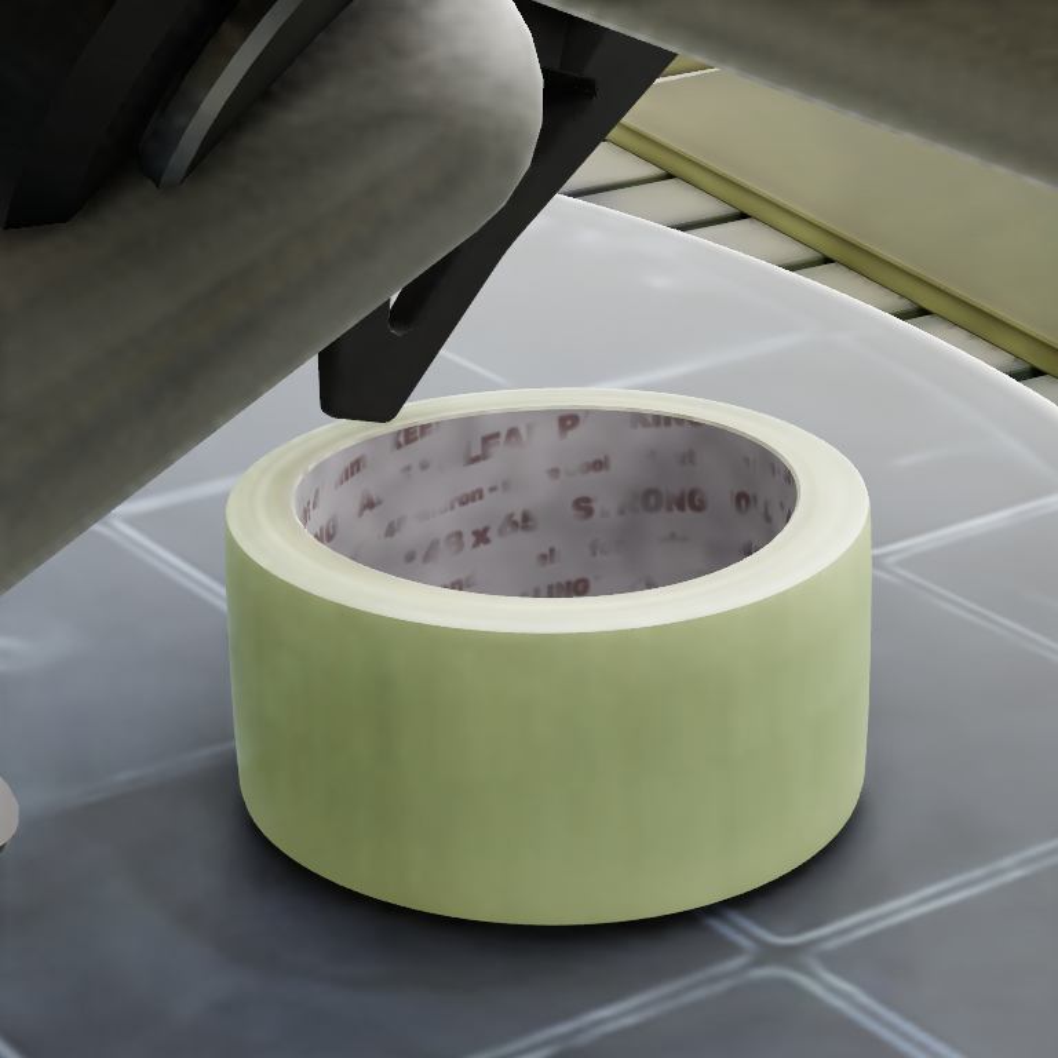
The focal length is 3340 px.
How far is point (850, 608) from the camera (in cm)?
48.8
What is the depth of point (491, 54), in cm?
23.5
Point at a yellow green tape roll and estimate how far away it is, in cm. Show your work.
Position in the image: (480, 714)
Edge pixels: (228, 657), (870, 657)
Span in pixels = 870 - 228 = 642 px
True span ~ 9.5 cm
Depth = focal length * true span / span in pixels = 3340 * 9.5 / 642 = 49.4 cm
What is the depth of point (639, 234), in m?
0.788
